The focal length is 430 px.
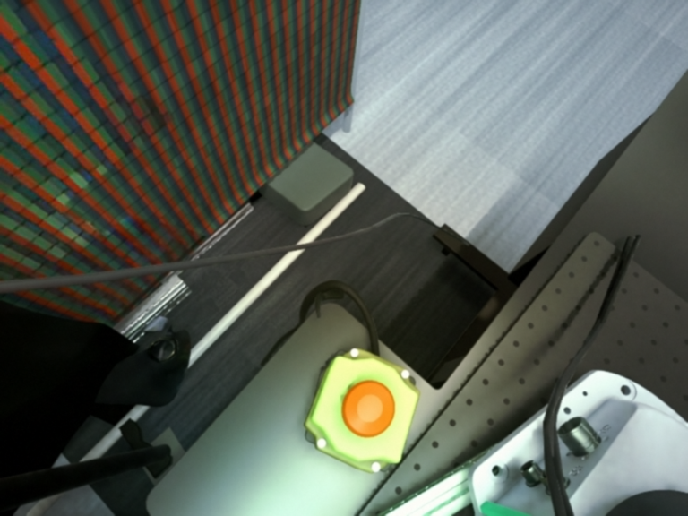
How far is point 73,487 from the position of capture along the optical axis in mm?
684

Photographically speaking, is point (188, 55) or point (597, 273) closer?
point (597, 273)

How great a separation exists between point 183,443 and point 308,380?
91.7 cm

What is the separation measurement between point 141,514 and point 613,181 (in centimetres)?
125.6

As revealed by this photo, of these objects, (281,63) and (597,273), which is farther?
(281,63)

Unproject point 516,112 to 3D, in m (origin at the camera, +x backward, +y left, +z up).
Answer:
(-1.598, -0.644, 0.544)

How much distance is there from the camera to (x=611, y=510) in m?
0.244

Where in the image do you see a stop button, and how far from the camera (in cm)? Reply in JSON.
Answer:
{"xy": [369, 386], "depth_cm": 32.8}

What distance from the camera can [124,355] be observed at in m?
1.118

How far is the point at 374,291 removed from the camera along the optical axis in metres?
1.325

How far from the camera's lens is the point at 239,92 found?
89.0 centimetres

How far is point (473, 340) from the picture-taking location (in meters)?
1.208

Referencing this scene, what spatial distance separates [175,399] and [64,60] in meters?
0.906

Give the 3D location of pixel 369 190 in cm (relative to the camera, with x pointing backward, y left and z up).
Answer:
(-144.5, -8.6, 22.8)

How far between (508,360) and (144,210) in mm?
784

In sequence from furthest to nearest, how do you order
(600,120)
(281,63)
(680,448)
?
1. (600,120)
2. (281,63)
3. (680,448)

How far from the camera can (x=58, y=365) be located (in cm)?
92.9

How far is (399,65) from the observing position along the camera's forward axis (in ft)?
5.371
